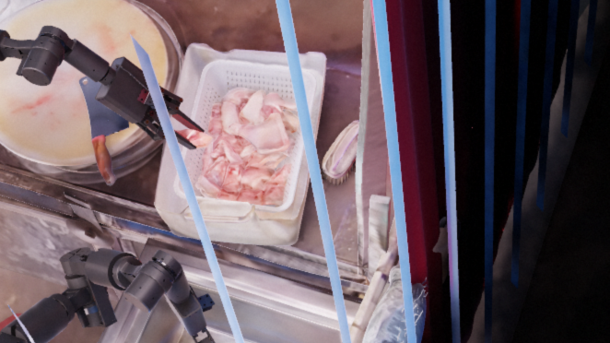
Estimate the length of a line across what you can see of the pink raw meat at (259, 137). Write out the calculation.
Physical size ≈ 6.6 cm
Opposite edges: (256, 124), (263, 154)
Size in the image = sqrt((263 - 256)^2 + (154 - 124)^2) = 31 px
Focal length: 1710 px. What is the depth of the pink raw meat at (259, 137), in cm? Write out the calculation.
Distance from the camera = focal length * physical size / size in the image = 1710 * 6.6 / 31 = 364.1 cm
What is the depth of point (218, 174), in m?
3.55
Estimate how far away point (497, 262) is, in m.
4.31
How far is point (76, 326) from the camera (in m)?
4.38
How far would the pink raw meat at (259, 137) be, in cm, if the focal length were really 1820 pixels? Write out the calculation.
Distance from the camera = focal length * physical size / size in the image = 1820 * 6.6 / 31 = 387.5 cm
